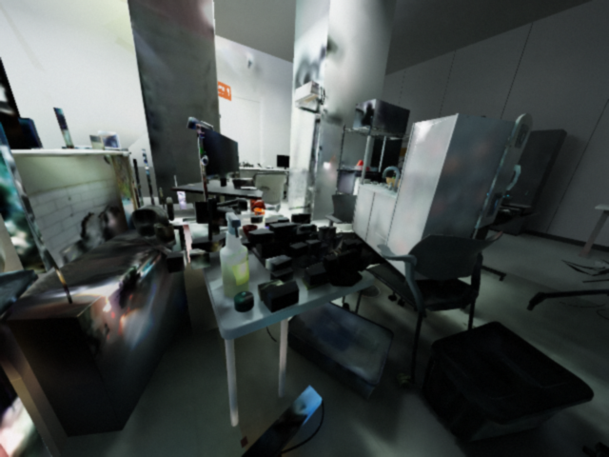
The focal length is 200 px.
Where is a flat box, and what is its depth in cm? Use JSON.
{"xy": [355, 348], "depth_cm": 104.0}
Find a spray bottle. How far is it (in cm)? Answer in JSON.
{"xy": [234, 279], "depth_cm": 63.2}
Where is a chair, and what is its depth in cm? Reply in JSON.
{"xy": [462, 263], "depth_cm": 95.2}
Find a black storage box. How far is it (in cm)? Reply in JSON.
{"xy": [546, 386], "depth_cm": 78.2}
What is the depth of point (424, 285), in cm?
113.9
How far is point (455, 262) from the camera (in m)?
0.940
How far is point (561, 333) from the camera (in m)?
1.429
